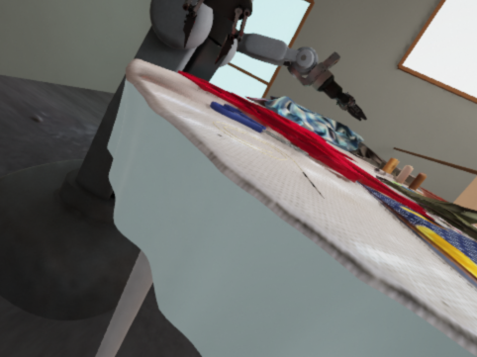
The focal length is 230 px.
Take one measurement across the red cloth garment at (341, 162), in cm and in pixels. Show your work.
True size ≈ 40.4 cm
Edge pixels: (219, 87), (435, 220)
Size in the image = √((435 - 219)² + (220 - 87)²) = 254 px
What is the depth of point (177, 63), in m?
0.55
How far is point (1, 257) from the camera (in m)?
0.56
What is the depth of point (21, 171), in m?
0.74
